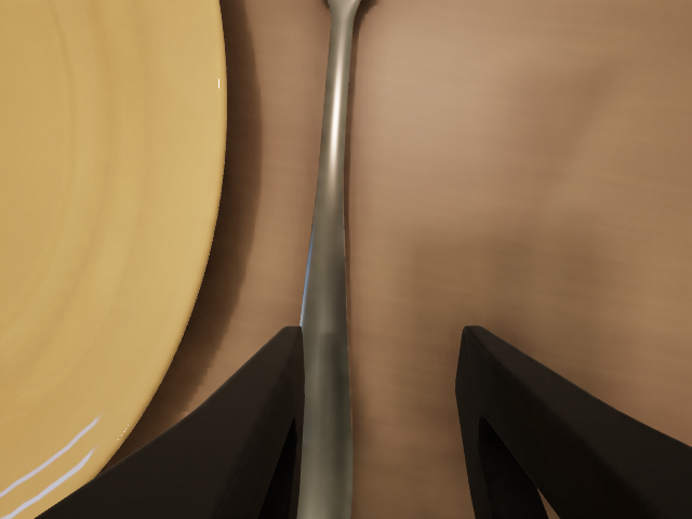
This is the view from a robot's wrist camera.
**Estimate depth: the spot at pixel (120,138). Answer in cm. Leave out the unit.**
10.9

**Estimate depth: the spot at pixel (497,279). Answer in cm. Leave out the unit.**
10.8

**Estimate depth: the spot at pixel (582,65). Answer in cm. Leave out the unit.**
10.2

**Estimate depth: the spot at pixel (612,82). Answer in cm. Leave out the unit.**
10.1

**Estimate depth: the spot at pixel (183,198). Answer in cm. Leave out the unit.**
9.6

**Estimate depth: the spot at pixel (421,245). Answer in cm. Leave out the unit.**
11.0

